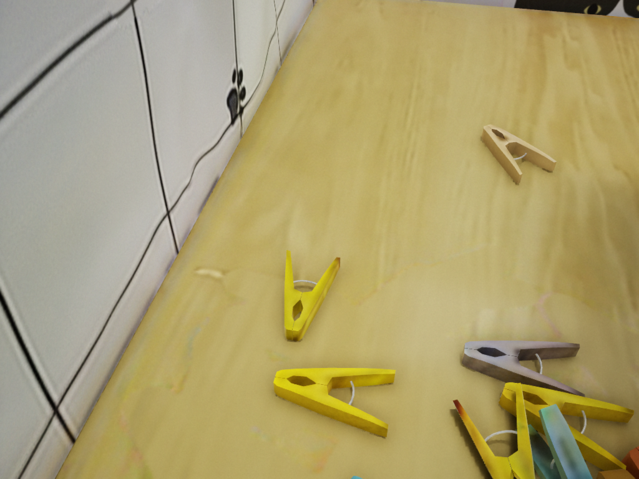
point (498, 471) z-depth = 24 cm
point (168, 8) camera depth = 27 cm
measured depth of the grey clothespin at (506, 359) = 28 cm
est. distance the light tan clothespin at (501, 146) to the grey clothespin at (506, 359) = 17 cm
